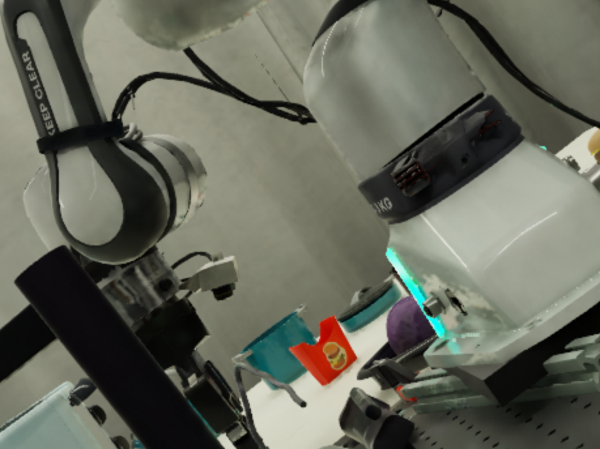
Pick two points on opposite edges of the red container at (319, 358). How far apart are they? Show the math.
Real span: about 7.0 cm
Opposite edges: (306, 368), (345, 336)
Apparent span = sqrt((345 - 306)^2 + (368 - 336)^2) = 50 px
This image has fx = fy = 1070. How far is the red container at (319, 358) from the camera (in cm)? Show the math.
Distance from the camera = focal length * real span / apparent span = 1070 * 7.0 / 50 = 149.8 cm
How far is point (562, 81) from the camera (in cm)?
249.9
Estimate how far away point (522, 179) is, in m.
0.695
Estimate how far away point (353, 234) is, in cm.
225.8
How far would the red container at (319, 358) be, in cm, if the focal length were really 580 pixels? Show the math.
Distance from the camera = focal length * real span / apparent span = 580 * 7.0 / 50 = 81.2 cm
